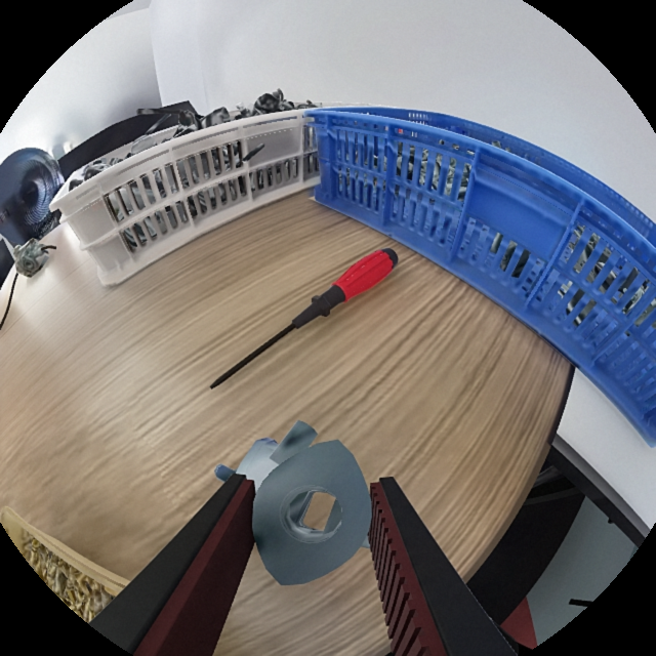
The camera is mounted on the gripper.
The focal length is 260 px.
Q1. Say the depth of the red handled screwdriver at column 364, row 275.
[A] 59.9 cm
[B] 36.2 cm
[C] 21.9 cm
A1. C

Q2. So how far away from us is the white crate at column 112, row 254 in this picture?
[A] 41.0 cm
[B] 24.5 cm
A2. B

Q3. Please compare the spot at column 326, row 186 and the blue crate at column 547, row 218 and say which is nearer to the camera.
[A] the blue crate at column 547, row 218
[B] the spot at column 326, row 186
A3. A

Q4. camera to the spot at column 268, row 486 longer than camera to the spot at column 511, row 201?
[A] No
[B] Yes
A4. A

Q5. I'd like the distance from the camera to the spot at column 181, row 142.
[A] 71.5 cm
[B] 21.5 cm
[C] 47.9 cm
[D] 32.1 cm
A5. B

